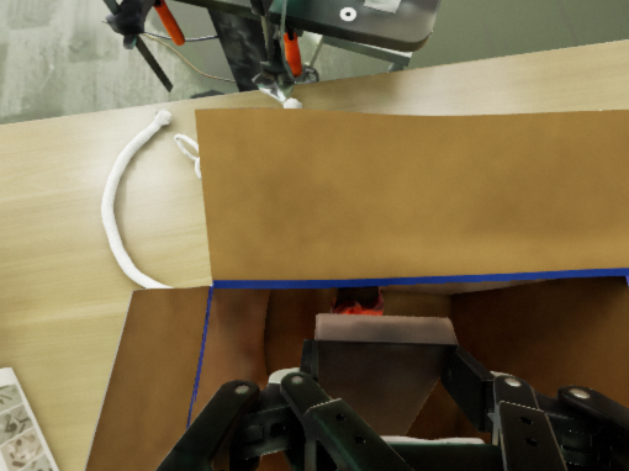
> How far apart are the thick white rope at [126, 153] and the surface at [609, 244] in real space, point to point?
~51.2 cm
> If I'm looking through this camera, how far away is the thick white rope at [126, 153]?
~43.6 cm
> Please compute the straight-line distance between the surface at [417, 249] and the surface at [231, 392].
~11.3 cm
